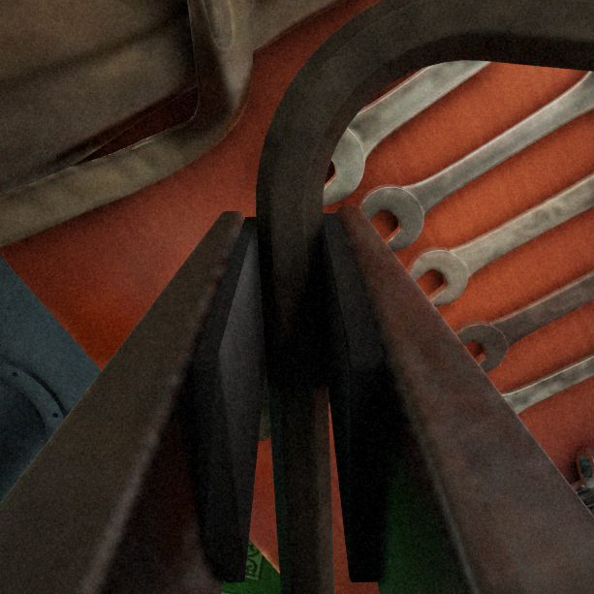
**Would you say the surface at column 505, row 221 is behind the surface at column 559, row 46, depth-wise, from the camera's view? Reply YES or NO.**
YES

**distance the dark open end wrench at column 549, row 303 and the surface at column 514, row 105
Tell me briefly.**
About 9.6 cm, straight-line.

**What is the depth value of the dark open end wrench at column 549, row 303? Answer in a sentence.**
It's about 24.3 cm away.

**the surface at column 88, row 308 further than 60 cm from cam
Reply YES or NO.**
NO

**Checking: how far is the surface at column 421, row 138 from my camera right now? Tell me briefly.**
Estimated at 21.7 cm.

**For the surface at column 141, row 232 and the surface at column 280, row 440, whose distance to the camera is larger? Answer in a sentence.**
The surface at column 141, row 232 lies farther out.

